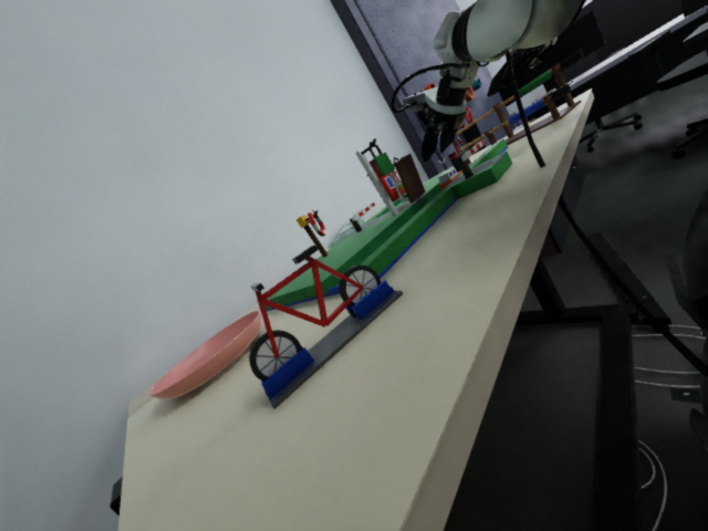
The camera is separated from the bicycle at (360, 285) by 28.4 cm.
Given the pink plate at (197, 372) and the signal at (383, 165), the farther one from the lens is the signal.
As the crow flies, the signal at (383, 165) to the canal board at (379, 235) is 13.9 cm.
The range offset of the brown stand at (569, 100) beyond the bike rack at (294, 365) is 44.3 cm.
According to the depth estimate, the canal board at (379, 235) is 52.2 cm from the camera.
